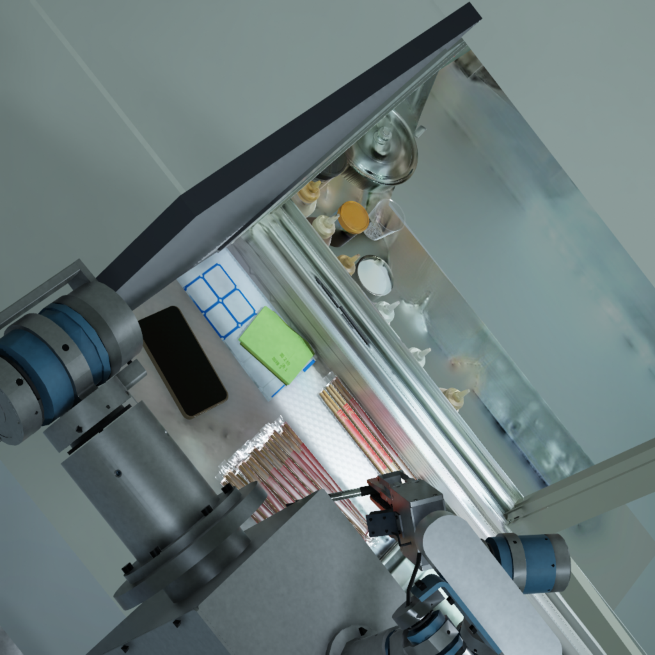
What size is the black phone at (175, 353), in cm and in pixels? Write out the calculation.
Physical size ~ 15.1 cm
Endpoints: (153, 313), (208, 410)
Size in pixels = sqrt((208 - 153)**2 + (410 - 313)**2) = 112 px
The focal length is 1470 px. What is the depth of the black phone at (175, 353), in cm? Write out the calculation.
Depth = focal length * physical size / size in pixels = 1470 * 15.1 / 112 = 198.2 cm
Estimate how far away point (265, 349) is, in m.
2.067
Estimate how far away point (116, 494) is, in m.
1.302
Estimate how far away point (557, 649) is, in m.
1.186
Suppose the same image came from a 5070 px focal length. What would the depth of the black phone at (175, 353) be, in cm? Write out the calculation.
Depth = focal length * physical size / size in pixels = 5070 * 15.1 / 112 = 683.5 cm
